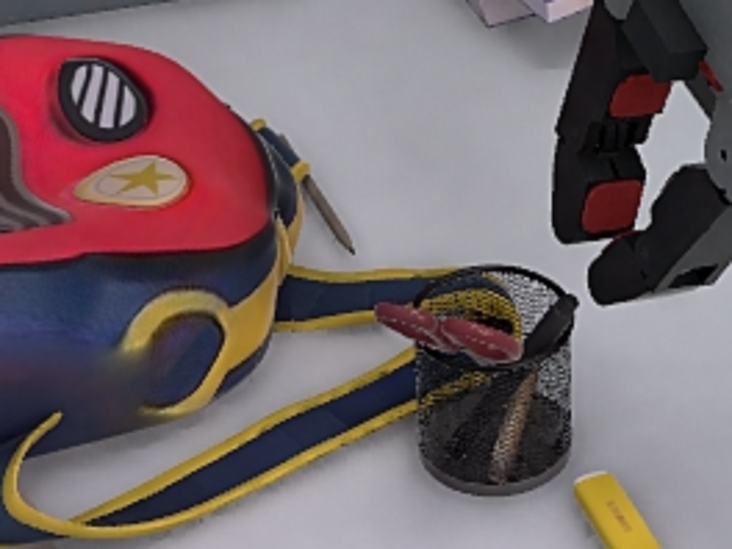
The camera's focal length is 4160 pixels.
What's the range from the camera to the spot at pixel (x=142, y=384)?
The spot at pixel (x=142, y=384) is at a depth of 2.32 metres.
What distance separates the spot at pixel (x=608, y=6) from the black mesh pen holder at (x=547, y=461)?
The black mesh pen holder at (x=547, y=461) lies at a distance from the spot at pixel (x=608, y=6) of about 0.28 metres.
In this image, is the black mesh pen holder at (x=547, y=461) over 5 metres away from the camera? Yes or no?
no
